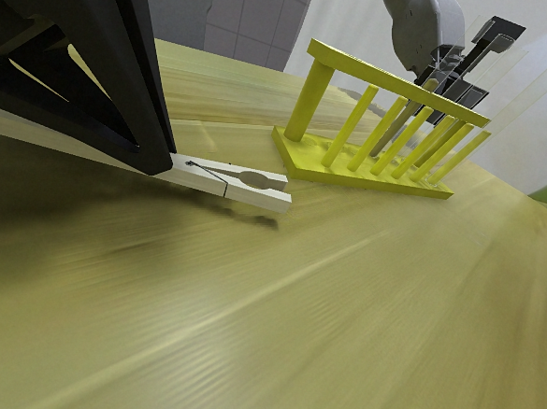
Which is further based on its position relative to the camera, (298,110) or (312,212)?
(298,110)

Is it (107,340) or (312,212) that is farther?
(312,212)

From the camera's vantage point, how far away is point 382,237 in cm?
16.9

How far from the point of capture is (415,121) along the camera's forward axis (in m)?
0.186

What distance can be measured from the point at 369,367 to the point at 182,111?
236 mm

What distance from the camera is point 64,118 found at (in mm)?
76

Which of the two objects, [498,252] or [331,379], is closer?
[331,379]

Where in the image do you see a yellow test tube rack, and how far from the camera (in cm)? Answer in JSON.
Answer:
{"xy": [330, 162], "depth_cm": 19.2}

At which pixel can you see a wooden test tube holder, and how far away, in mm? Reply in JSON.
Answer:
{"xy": [199, 172], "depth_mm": 110}

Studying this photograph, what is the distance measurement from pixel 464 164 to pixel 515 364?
47.5 centimetres

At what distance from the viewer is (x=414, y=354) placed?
4.20 inches

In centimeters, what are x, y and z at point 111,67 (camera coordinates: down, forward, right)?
(-4.3, 6.4, -5.2)

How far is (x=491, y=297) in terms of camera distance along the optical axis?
6.47 inches

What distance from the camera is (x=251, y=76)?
38.1cm

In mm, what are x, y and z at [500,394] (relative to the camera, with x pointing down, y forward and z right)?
(98, 109, 116)

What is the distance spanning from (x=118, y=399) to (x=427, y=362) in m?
0.135

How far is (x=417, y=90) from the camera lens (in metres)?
0.192

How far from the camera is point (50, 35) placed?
3.07 inches
